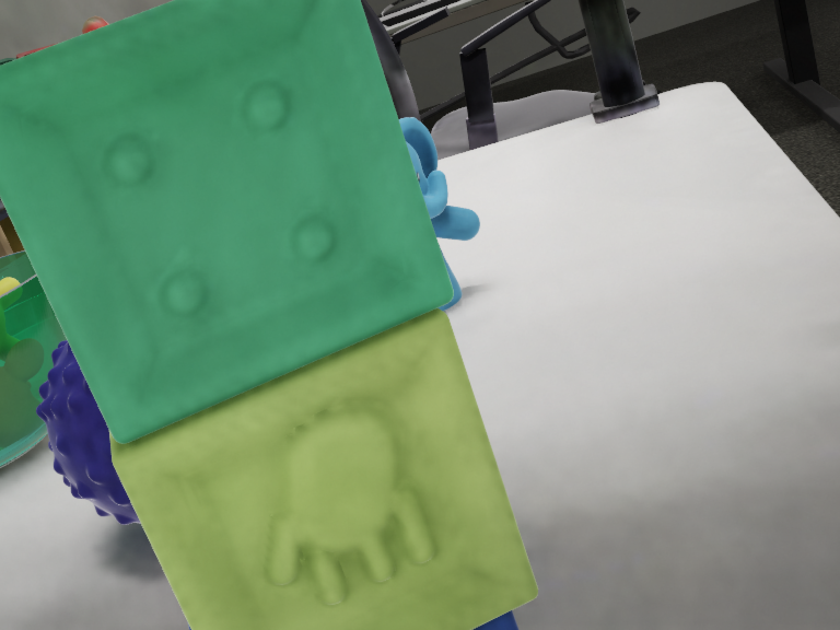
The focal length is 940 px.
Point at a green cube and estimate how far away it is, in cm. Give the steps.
Location: (278, 135)
Opposite edges: (32, 266), (394, 108)
Size in pixels = sqrt((394 - 32)^2 + (266 - 108)^2) = 395 px
Real size ≈ 5.4 cm
Distance from the camera = focal length * real size / size in pixels = 940 * 5.4 / 395 = 12.9 cm
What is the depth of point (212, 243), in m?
0.132
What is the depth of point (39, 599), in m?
0.328
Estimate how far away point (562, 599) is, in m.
0.234
